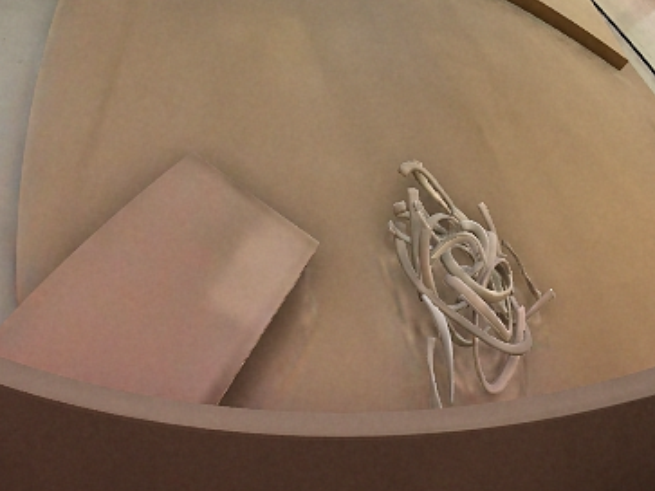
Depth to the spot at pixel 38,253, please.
Approximately 11.9 centimetres
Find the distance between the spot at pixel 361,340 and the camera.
Approximately 14.1 centimetres
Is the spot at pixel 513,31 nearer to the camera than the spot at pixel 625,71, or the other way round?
The spot at pixel 513,31
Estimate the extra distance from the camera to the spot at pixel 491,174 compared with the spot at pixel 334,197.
Approximately 3.5 centimetres
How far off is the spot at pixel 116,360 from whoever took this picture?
Approximately 9.9 centimetres
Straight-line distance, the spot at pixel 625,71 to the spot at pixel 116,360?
Approximately 54.7 centimetres
